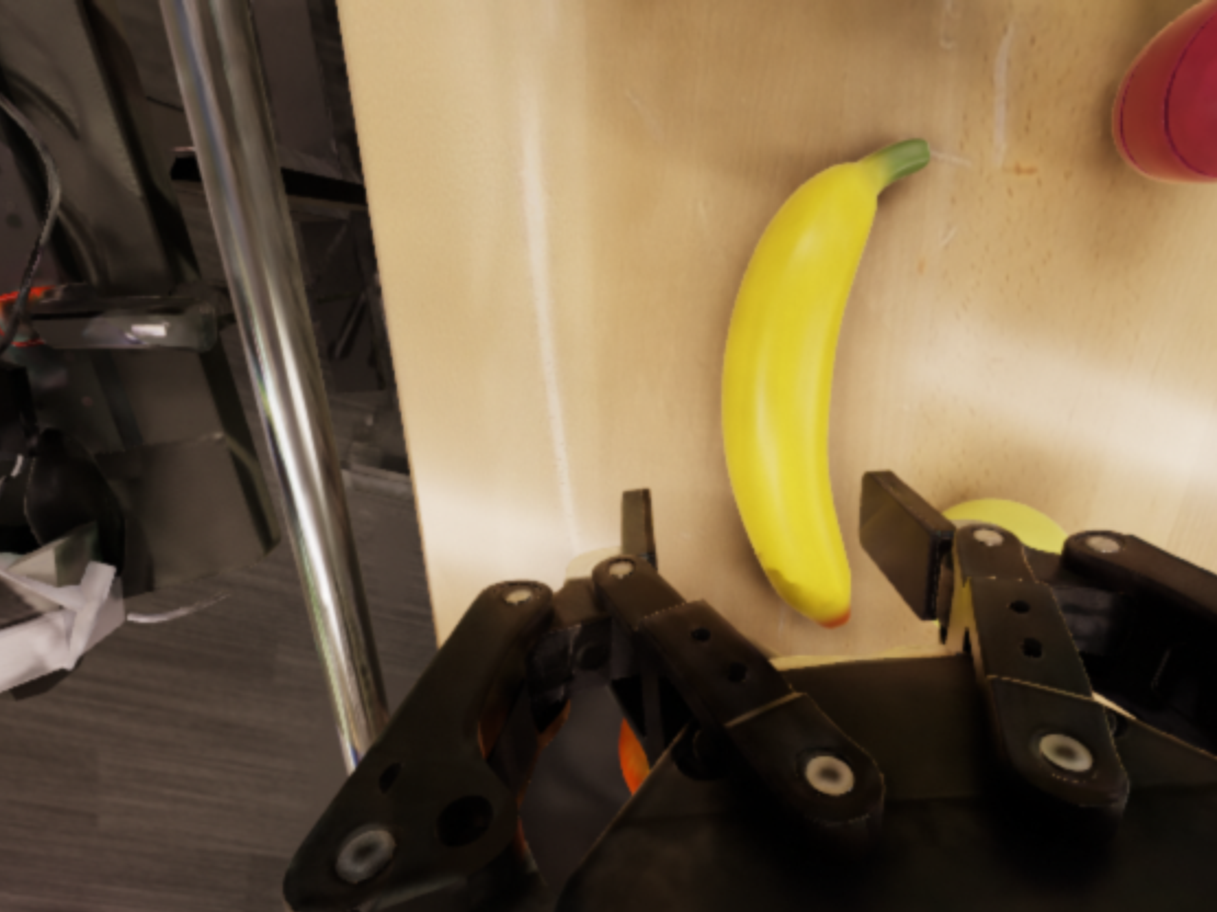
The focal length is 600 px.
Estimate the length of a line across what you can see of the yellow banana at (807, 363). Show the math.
Actual size: about 14.5 cm
Endpoints: (770, 582), (842, 164)
Size in the image = sqrt((842 - 770)^2 + (582 - 164)^2) = 424 px
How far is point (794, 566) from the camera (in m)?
0.223
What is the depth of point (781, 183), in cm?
20.6
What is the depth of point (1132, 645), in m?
0.103
